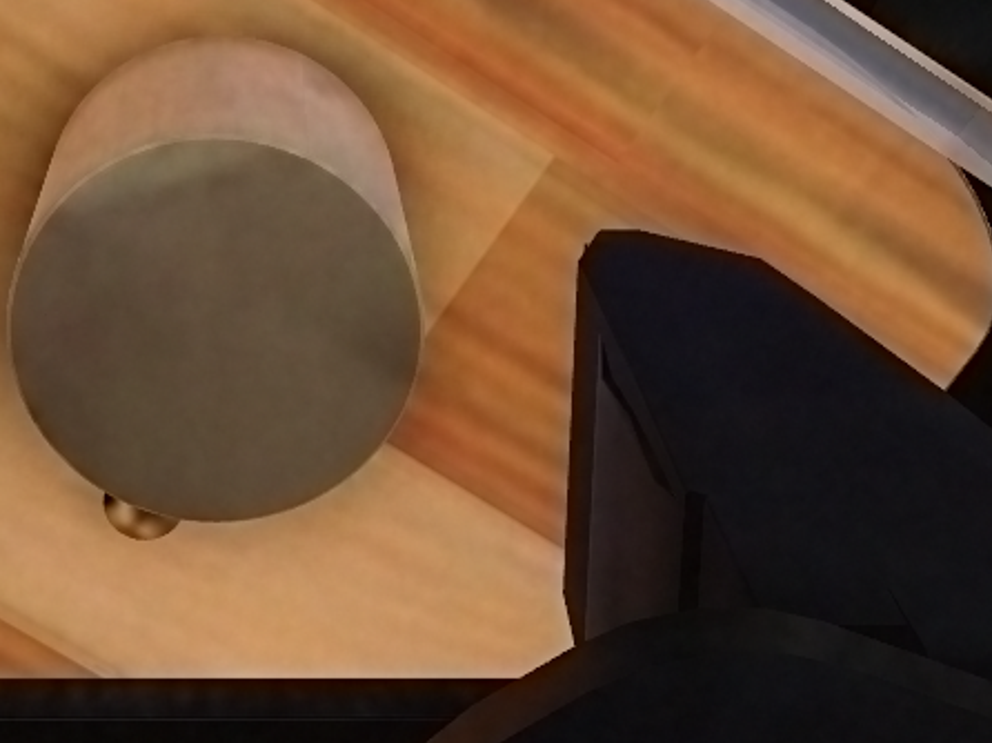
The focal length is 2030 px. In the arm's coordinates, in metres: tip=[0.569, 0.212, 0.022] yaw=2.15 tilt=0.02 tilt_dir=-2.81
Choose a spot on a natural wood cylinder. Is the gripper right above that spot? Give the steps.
Natural wood cylinder: at (259, 345)
Spot straight below the gripper: (228, 321)
Offset right in the image ≈ 0.003 m
Offset up in the image ≈ -0.002 m
Image right, in the arm's axes = (cos(yaw), sin(yaw)) = (cos(2.15), sin(2.15)) = (-0.547, 0.837)
Image up, in the arm's axes = (-sin(yaw), cos(yaw)) = (-0.837, -0.547)
Move = offset right × image right + offset up × image up = 0.003 × (-0.547, 0.837) + (-0.002) × (-0.837, -0.547) = (0.000, 0.004) m
Target = tip + move = (0.569, 0.212) + (0.000, 0.004) = (0.569, 0.216) m
Length of the move = √(0.000² + 0.004²) = 0.004 m
Lined up (within 0.02 m)? 0.004 < 0.02, so yes
